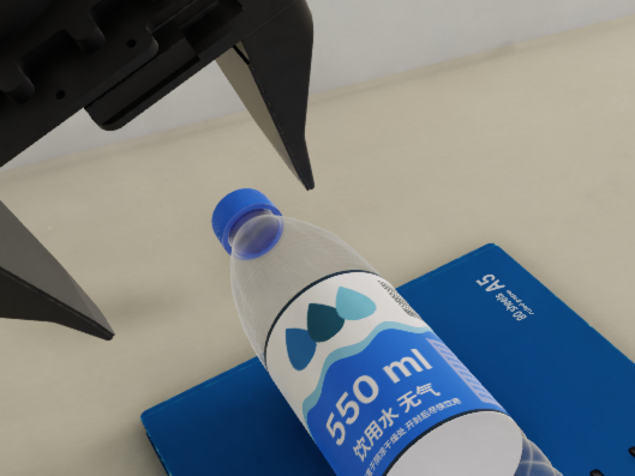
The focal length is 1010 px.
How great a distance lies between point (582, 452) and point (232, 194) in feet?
0.65

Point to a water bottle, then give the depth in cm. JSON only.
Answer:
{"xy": [333, 338], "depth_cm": 37.3}

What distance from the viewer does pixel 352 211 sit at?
0.54 m

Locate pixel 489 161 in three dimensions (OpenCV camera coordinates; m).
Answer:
(0.096, -0.043, 0.560)

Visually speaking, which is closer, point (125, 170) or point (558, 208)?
point (558, 208)

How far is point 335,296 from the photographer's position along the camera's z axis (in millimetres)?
387

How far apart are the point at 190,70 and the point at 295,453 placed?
0.694 ft

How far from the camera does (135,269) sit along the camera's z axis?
0.53 m

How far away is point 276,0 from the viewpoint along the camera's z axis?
0.24 meters

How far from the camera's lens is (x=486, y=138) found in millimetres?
576

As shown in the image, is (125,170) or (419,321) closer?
(419,321)

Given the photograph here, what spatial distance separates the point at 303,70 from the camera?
0.27 meters

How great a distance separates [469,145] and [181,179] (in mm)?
167

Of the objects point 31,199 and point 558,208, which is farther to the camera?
point 31,199

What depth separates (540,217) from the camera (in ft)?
1.71

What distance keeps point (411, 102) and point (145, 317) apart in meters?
0.22

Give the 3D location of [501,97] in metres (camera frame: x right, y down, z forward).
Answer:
(0.111, -0.085, 0.603)

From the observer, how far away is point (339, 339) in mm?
371
